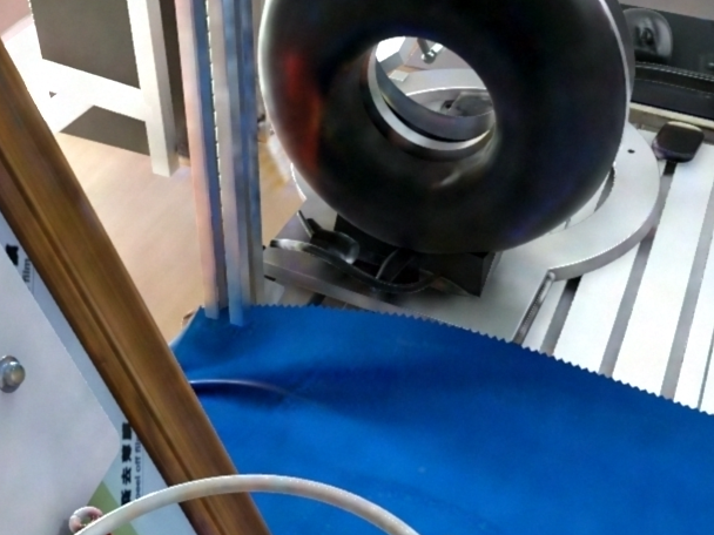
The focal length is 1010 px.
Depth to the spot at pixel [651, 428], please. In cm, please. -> 60.9
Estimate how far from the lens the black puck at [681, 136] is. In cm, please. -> 85.8
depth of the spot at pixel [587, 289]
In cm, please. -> 72.1
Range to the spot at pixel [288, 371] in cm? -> 64.0
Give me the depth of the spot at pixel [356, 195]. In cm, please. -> 68.7
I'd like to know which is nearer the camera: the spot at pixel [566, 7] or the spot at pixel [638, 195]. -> spot at pixel [566, 7]
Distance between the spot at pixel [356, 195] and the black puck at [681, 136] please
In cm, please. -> 32.8
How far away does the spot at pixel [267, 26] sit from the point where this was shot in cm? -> 65.0
